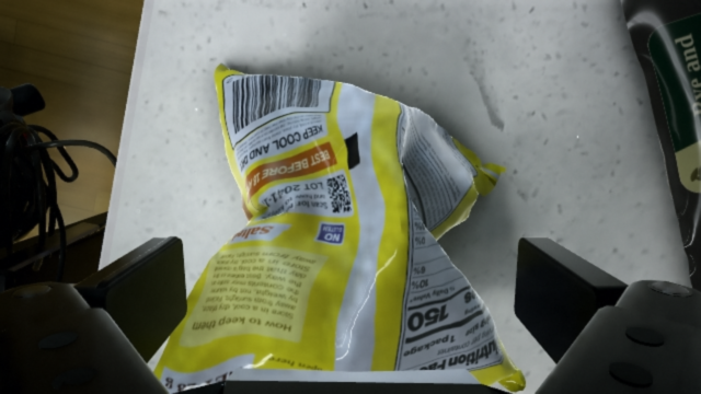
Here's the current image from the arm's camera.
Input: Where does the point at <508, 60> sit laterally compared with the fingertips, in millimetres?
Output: 69 millimetres to the right.
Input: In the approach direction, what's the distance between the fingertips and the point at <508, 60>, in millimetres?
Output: 78 millimetres.
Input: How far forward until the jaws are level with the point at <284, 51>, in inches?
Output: 3 inches.
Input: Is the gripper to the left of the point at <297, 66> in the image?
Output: No.
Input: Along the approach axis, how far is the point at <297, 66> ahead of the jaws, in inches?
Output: 3 inches.
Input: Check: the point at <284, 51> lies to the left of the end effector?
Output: Yes.
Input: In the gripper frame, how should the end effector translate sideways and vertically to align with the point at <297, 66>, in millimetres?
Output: 23 millimetres to the left and 62 millimetres up.
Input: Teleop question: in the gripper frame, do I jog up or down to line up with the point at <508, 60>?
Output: Up.
